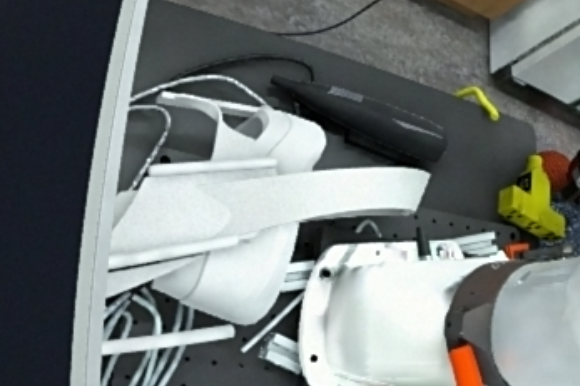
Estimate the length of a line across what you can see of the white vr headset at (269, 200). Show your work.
Real span ≈ 17.8 cm
Edge pixels: (246, 323), (286, 113)
Apparent span = √((286 − 246)² + (323 − 113)²) = 214 px
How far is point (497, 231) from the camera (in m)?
0.61
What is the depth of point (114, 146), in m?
0.17
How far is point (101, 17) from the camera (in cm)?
19.0
